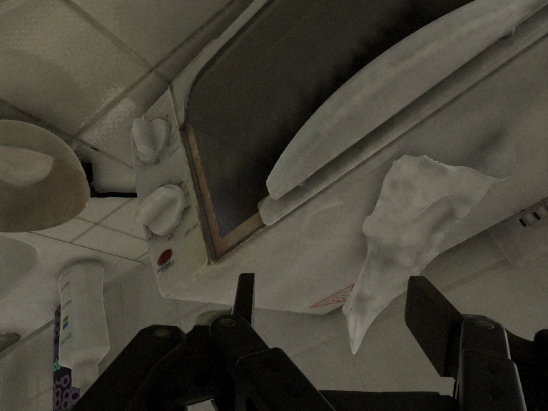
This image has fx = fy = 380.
From where the picture was taken, point (545, 122) is about 22.4 centimeters away.
In camera coordinates, the white soap bottle located at (88, 338) has a depth of 50.4 centimeters.
From the viewpoint of this photo, the white napkin located at (415, 193) is 21.4 centimeters away.
In the real scene, the white napkin located at (415, 193) and the white soap bottle located at (88, 338) are separated by 47.4 centimeters, point to point.
In the real scene, point (312, 409) and point (417, 191) are separated by 16.4 centimeters, point to point.
